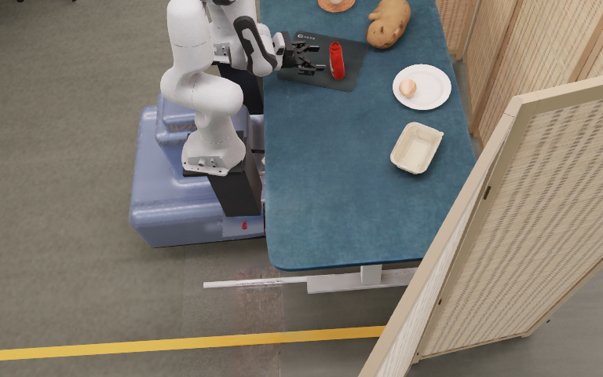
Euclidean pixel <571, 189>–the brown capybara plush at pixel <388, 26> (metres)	1.1
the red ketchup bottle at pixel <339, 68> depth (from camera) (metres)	2.0
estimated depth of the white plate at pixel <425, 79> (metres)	2.0
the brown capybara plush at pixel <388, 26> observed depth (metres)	2.0
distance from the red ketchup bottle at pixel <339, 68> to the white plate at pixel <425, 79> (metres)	0.3
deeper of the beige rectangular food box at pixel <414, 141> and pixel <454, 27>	pixel <454, 27>
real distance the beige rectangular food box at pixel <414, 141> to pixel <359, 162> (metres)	0.2
